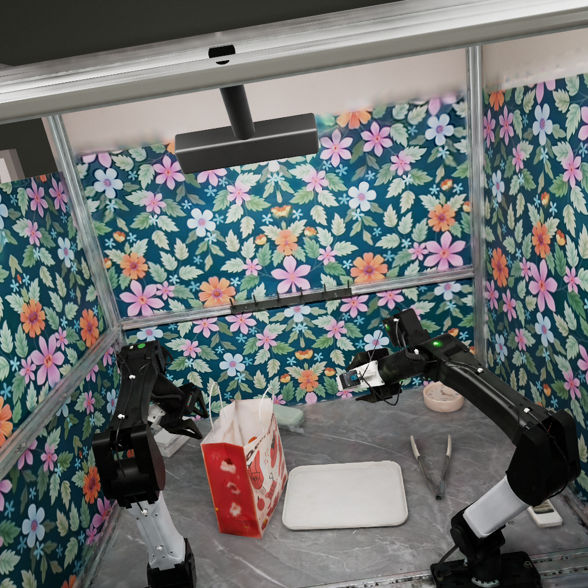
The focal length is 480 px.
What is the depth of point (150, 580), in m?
0.944
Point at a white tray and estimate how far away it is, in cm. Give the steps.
Position in the image: (314, 486)
Endpoints: (284, 498), (404, 492)
Size in the image = sqrt((404 - 284)^2 + (498 - 492)^2) = 120 px
Physical size ≈ 30.9 cm
Distance from the camera = focal length * physical size / size in the image = 480 * 30.9 / 120 = 123.6 cm
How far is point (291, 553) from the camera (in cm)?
111.1
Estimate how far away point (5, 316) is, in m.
1.082
